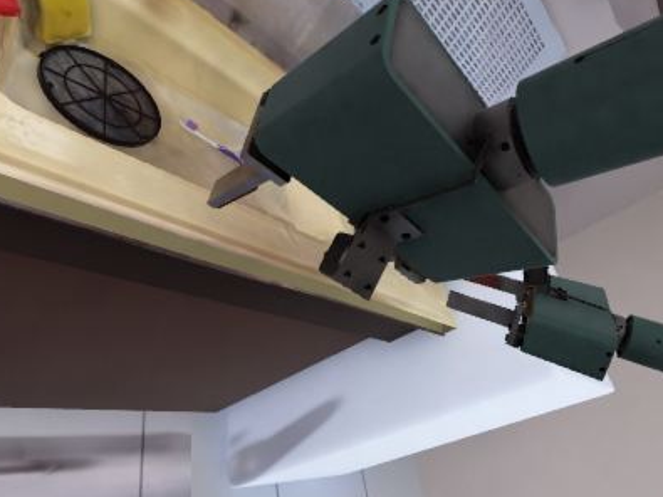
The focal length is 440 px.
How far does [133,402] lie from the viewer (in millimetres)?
1205

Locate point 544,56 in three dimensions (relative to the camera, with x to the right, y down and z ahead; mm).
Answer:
(510, -456, 1026)

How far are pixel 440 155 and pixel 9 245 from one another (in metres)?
0.550

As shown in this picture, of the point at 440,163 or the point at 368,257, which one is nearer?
the point at 440,163

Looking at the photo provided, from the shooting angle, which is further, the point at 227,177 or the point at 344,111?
the point at 227,177

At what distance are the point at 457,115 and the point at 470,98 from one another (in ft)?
0.068

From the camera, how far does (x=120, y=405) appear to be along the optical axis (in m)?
1.208

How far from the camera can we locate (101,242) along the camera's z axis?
0.556m

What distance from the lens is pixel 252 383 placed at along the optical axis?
1.265 m

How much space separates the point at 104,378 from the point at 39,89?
2.189 ft

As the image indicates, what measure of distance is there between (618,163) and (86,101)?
0.689 meters

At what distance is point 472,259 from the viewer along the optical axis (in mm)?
237

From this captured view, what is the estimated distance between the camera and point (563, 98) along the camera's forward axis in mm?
153

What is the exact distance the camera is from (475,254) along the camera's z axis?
0.231 m

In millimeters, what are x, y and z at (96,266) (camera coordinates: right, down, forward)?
(-304, 23, 595)

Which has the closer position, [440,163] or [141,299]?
[440,163]

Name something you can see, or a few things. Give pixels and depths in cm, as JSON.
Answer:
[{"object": "round black disc", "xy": [86, 76], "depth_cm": 67.1}, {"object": "yellow sink basin", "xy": [128, 34], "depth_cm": 73.2}]

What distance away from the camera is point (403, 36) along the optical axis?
15.6 cm
